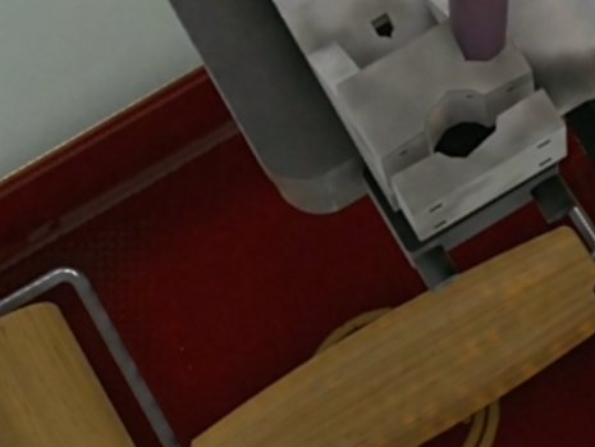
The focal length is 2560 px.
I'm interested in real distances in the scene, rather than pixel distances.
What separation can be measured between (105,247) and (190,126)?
0.033m

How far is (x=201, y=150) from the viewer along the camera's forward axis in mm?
573

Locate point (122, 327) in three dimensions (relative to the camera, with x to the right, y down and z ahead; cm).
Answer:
(-3.9, 2.3, 56.6)

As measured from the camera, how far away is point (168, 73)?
22.88 inches

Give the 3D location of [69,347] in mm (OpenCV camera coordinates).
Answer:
(-49, 26, 543)

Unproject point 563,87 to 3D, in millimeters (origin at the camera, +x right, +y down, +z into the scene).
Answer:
(31, -16, 305)

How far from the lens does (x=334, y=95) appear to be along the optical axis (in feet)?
0.961

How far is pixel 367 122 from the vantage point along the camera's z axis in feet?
0.923

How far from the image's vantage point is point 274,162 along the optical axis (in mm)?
314

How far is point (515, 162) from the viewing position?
282mm

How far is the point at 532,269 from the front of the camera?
532mm

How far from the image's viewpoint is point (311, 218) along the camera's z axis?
0.568 m

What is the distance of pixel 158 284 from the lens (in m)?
0.567
